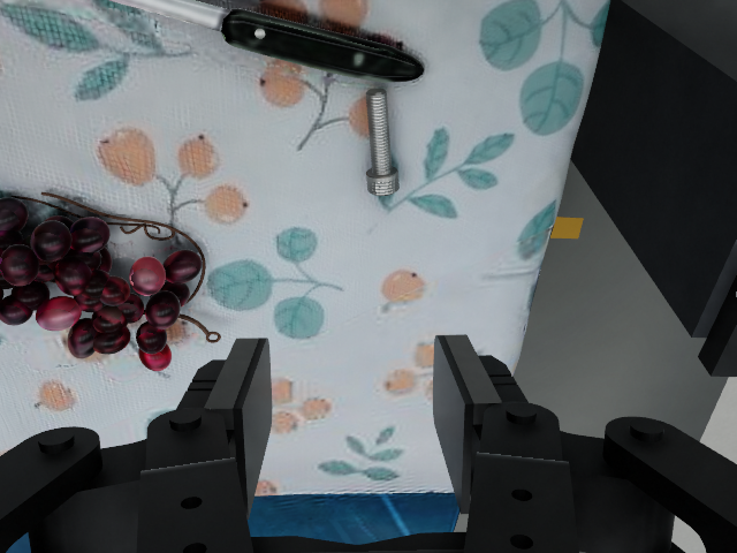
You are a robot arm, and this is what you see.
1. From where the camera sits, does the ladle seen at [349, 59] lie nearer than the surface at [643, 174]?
yep
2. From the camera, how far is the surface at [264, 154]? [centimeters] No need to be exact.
It's about 34 cm away.
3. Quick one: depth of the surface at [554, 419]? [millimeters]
I'd estimate 113 mm.
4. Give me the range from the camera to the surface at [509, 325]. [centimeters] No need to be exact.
41 cm from the camera.
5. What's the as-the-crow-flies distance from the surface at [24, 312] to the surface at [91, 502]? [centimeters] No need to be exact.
I'd say 27 cm.
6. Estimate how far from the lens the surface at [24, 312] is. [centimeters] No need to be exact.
34 cm from the camera.
